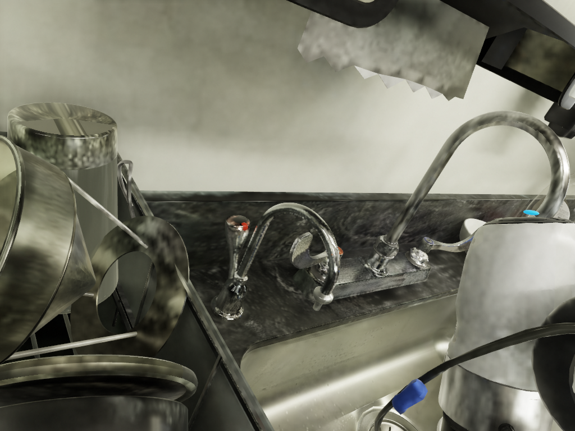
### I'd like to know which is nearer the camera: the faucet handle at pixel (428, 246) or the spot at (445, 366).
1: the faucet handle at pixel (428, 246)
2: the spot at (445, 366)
2

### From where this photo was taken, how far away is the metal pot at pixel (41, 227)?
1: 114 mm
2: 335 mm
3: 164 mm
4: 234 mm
3

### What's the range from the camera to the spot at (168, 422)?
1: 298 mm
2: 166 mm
2

